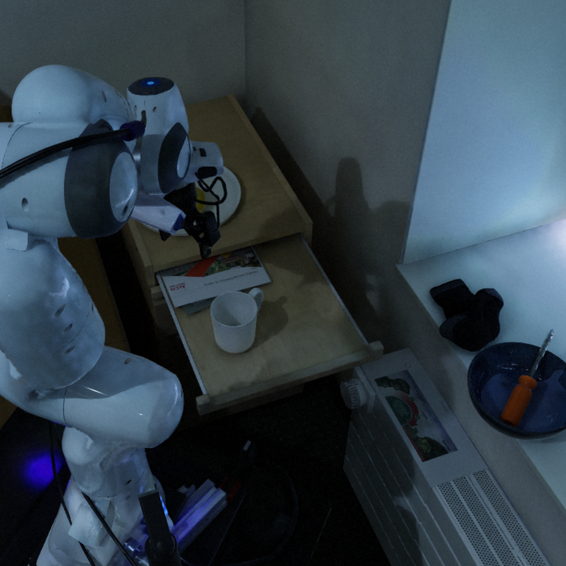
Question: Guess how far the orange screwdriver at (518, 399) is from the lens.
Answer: 1.36 m.

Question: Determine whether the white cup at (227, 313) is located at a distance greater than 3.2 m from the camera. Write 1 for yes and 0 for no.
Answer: 0

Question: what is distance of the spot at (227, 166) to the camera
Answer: 1.91 m.

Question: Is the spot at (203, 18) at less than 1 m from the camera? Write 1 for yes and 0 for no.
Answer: 0

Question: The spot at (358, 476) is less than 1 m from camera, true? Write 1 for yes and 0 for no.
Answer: 0

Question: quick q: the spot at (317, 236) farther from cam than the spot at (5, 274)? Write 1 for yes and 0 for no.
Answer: 1

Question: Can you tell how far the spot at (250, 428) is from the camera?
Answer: 2.25 m.

